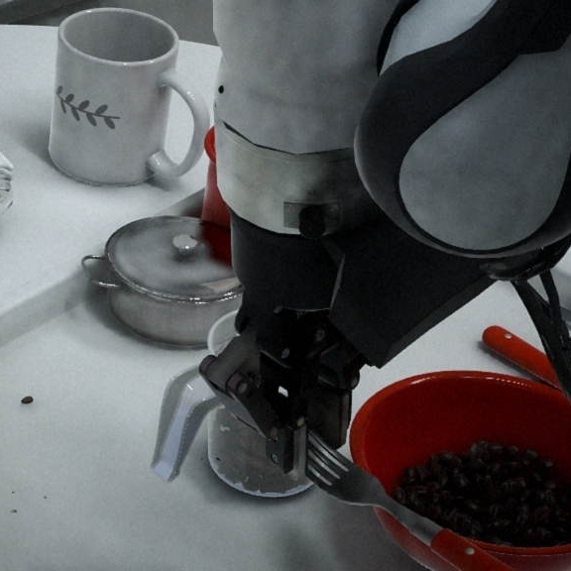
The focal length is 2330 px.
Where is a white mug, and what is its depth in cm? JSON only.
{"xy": [117, 54], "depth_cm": 161.8}
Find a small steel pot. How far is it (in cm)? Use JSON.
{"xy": [144, 306], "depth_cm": 141.5}
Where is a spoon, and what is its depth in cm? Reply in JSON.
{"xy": [509, 341], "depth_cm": 144.4}
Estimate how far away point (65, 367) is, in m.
1.400
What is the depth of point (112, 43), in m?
1.613
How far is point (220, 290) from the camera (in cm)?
141.1
